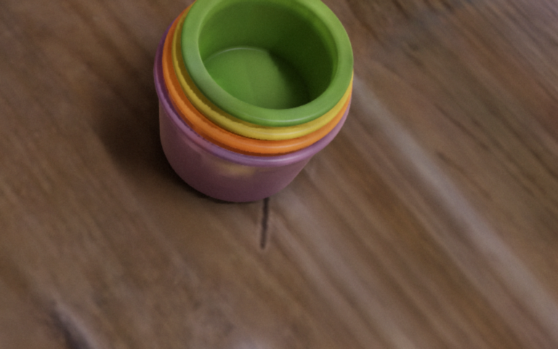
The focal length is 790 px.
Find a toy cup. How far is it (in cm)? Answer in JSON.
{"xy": [221, 56], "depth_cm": 25.1}
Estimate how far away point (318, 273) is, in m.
0.256
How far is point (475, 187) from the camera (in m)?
0.284
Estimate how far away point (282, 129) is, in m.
0.217
